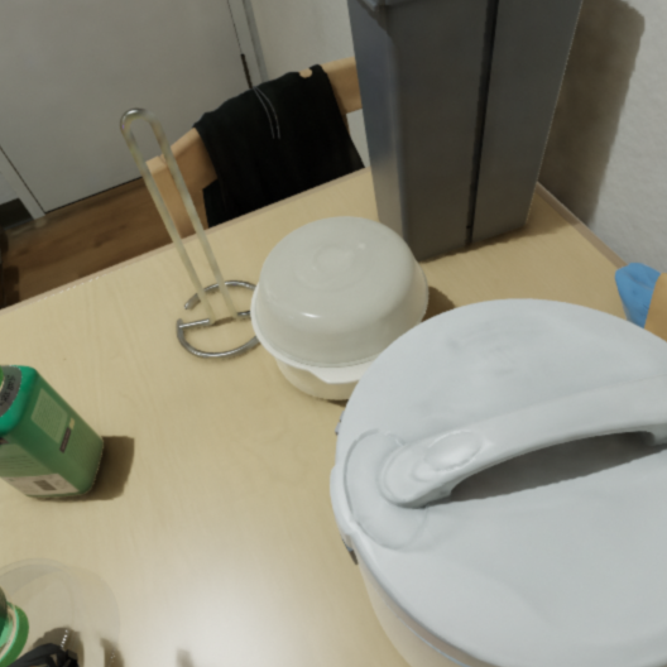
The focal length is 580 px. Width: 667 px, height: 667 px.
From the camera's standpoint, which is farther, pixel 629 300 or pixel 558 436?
pixel 629 300

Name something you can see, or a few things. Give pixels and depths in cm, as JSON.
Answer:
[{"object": "white domed kitchenware", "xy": [341, 294], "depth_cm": 59.8}, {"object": "large green bottle", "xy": [4, 428], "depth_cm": 53.3}, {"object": "silver paper towel holder", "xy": [224, 289], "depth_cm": 73.6}, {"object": "white container", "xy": [311, 378], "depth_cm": 65.2}, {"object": "white rice cooker", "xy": [519, 512], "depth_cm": 34.8}]

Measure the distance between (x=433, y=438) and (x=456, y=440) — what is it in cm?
1.5

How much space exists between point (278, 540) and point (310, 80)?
0.722m

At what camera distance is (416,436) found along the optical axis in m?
0.381

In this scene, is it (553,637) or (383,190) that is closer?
(553,637)

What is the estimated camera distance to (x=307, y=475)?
63.1 cm

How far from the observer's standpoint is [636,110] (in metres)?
0.678

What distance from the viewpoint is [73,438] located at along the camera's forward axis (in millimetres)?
623

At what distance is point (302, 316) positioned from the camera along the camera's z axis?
0.594m

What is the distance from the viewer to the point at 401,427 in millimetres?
385

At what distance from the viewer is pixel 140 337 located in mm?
792

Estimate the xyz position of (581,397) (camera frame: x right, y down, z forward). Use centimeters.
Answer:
(14.8, 3.8, 34.3)

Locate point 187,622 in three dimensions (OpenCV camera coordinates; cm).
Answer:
(-14.3, 28.3, 55.1)

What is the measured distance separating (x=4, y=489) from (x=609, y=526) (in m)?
0.650

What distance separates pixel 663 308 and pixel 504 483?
0.763 feet

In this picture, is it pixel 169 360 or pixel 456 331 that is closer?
pixel 456 331

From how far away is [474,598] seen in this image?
31.5 cm
